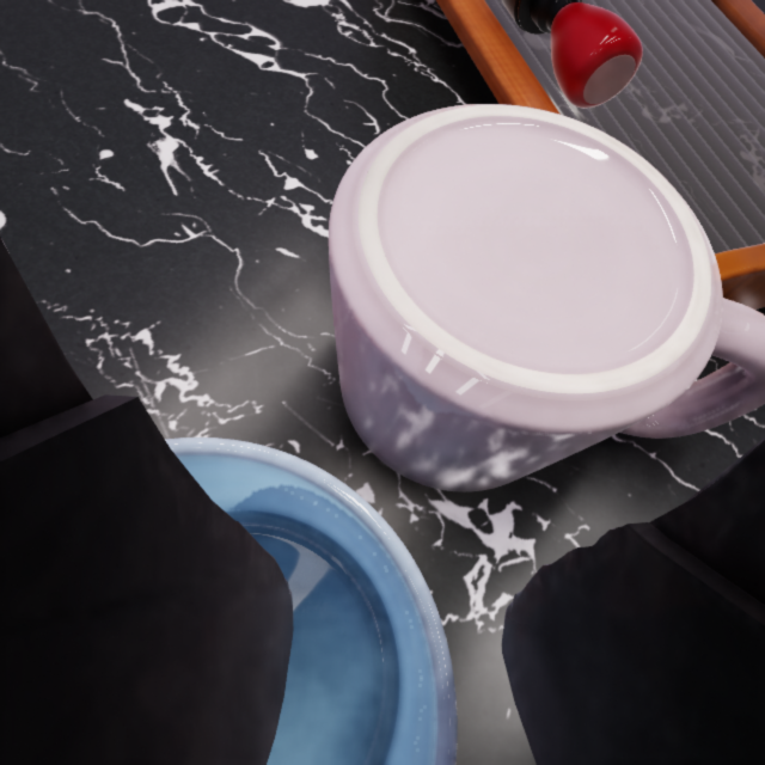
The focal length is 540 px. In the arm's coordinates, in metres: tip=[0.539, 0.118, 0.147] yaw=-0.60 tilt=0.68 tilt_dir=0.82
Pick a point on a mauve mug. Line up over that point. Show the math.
Mauve mug: at (458, 294)
Going straight down, the gripper lands at: (361, 603)
Offset right in the image ~ 0.015 m
Offset up in the image ~ 0.063 m
Image right, in the arm's axes = (cos(yaw), sin(yaw)) = (cos(-0.60), sin(-0.60)) = (0.825, -0.565)
Image up, in the arm's axes = (-sin(yaw), cos(yaw)) = (0.565, 0.825)
Move = offset right * image right + offset up * image up = 0.015 * (0.825, -0.565) + 0.063 * (0.565, 0.825) = (0.048, 0.044) m
New position = tip + move = (0.539, 0.118) + (0.048, 0.044) = (0.587, 0.162) m
Length of the move = sqrt(0.048**2 + 0.044**2) = 0.065 m
Lined up before moving (within 0.02 m)? 0.065 >= 0.02, so no
